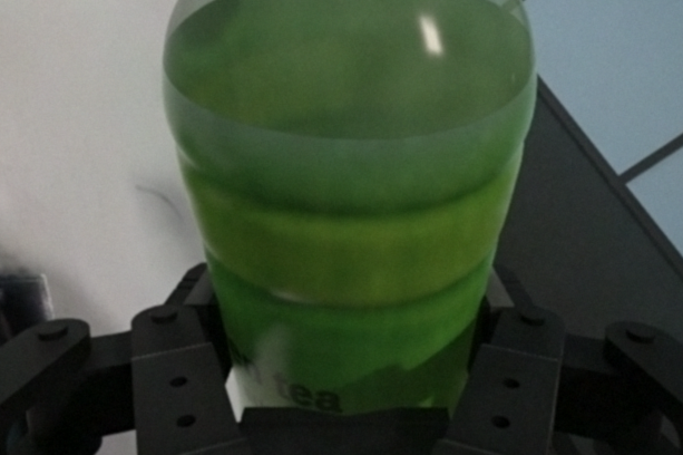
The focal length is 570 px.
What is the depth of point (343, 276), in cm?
9.0
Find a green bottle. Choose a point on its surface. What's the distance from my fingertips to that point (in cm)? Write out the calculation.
Where the fingertips would meet: pixel (351, 284), depth: about 15.3 cm
Green bottle: pixel (329, 164), depth: about 7.7 cm
Forward = object depth - fingertip depth = 7.7 - 15.3 = -7.6 cm
Right of the fingertips: about -0.1 cm
Down from the fingertips: about -3.1 cm
Straight-line distance = sqrt(forward^2 + right^2 + down^2) = sqrt((-7.6)^2 + (-0.1)^2 + (-3.1)^2) = 8.2 cm
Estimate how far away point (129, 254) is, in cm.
35.3
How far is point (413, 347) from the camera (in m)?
0.106
